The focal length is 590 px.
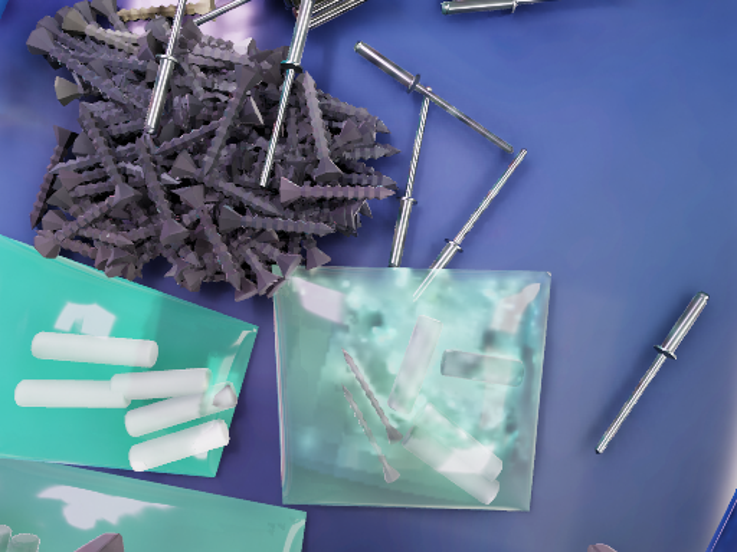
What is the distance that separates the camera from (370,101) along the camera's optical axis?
15.3 cm

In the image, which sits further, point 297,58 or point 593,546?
point 297,58

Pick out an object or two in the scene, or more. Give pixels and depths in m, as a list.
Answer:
- green bag (428, 383): 0.135 m
- metal rivet (668, 348): 0.145 m
- screw (195, 196): 0.138 m

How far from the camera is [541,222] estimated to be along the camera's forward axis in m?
0.15

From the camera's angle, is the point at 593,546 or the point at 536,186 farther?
the point at 536,186

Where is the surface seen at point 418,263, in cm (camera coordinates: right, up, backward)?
(1.3, 0.3, -15.0)

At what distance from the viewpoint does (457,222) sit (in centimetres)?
15.1

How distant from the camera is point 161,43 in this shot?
14.5 centimetres

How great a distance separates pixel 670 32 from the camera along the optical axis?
0.504ft

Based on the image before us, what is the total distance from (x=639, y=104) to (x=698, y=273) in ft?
0.15

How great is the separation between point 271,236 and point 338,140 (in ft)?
0.09

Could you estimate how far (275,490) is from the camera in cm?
14.8

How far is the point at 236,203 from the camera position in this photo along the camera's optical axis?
0.14m

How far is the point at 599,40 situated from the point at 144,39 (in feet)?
0.38

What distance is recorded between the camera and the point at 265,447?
0.486 ft

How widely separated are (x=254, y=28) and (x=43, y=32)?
0.05m

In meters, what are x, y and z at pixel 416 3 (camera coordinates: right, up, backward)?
(0.013, 0.071, -0.154)
